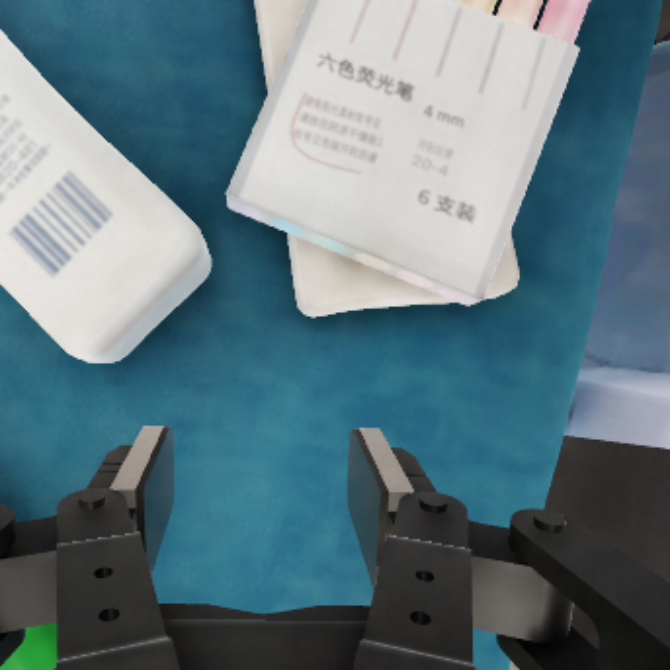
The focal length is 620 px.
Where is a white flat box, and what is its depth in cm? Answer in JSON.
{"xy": [323, 278], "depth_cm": 22.6}
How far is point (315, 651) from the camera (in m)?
0.08
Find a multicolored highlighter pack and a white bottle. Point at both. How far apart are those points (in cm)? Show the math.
Multicolored highlighter pack: pixel (467, 118), depth ≈ 21.4 cm
White bottle: pixel (110, 252), depth ≈ 20.4 cm
Offset in the image plane ≈ 12.9 cm
Depth offset = 21.4 − 20.4 = 1.0 cm
Total distance = √(offset in the image plane² + depth offset²) = √(12.9² + 1.0²) = 12.9 cm
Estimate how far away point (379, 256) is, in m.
0.21
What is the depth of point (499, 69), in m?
0.21
